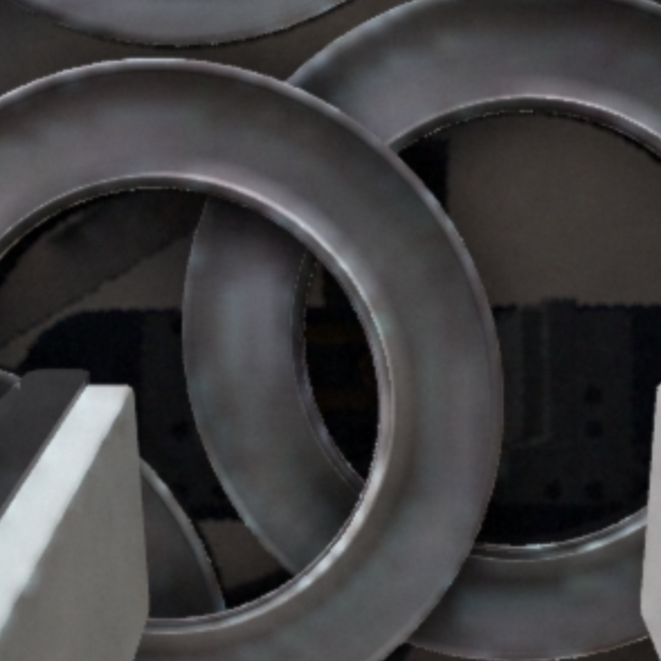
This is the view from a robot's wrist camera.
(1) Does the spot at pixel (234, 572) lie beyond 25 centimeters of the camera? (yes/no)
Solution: No
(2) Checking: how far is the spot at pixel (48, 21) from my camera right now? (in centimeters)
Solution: 12.4 centimeters
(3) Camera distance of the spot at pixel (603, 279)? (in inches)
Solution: 4.9 inches
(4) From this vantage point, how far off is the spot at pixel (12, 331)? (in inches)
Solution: 5.0 inches
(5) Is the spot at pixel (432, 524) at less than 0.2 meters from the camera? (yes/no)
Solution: Yes
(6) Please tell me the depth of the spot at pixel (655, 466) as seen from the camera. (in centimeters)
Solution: 8.4 centimeters
